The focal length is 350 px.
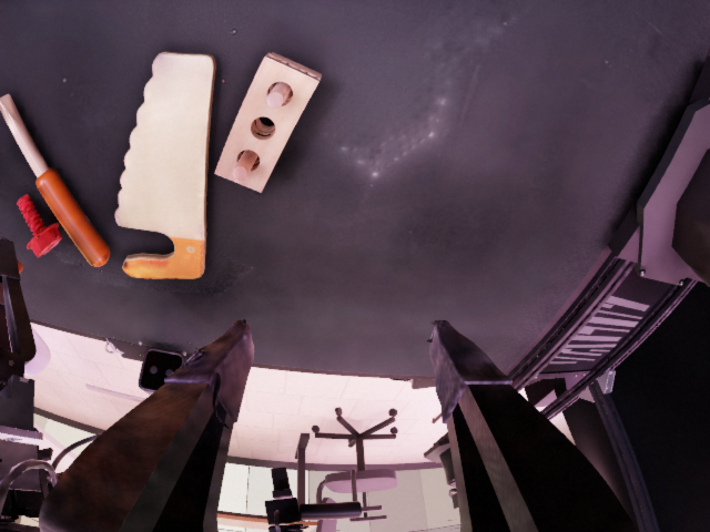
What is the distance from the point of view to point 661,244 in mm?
215

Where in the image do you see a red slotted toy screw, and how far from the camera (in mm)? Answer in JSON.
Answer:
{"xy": [46, 237], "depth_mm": 189}

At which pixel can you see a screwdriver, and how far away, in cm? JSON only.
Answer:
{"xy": [94, 242], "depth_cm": 20.8}

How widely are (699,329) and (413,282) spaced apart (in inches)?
16.82

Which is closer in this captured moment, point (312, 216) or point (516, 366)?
point (312, 216)

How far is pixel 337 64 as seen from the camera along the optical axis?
0.530ft

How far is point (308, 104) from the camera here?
0.577 feet

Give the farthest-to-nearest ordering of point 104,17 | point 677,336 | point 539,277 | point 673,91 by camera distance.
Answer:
point 677,336
point 539,277
point 673,91
point 104,17

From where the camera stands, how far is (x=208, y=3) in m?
0.13

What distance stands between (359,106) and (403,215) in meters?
0.08

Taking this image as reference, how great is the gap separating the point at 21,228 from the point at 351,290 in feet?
1.00

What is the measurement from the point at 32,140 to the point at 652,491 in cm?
74.1

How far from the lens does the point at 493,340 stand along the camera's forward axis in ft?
1.12

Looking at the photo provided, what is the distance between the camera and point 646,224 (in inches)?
7.86

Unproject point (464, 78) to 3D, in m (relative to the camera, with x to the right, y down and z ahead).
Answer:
(0.061, -0.105, 0.168)

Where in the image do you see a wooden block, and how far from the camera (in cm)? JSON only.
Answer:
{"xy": [291, 74], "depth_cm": 14.3}

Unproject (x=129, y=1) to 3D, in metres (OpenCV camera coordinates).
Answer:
(-0.121, -0.142, 0.120)

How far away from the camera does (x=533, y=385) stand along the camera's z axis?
1626mm

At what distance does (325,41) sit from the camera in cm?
15.2

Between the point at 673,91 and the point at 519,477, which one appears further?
the point at 673,91
